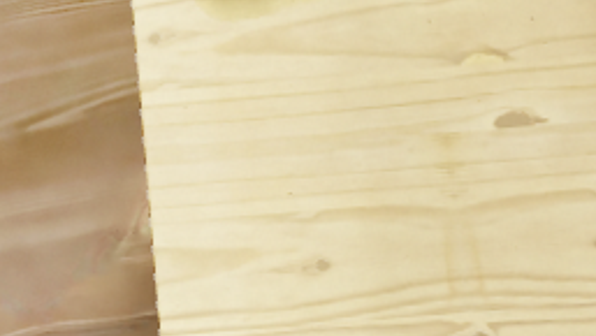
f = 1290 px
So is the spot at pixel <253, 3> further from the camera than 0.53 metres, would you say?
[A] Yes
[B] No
A
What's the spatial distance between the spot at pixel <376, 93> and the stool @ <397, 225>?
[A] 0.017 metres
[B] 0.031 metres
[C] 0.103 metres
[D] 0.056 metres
C
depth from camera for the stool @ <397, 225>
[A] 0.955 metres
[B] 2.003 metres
A
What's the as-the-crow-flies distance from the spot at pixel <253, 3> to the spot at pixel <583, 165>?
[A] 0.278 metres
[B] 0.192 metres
A
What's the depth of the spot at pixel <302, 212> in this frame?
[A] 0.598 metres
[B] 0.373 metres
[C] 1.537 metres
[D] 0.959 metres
D
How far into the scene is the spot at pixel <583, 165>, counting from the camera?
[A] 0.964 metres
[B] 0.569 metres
A
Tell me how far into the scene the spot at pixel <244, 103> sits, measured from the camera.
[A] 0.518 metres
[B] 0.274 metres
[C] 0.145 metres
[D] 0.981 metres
D
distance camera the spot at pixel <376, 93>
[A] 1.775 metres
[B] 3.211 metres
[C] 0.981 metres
C
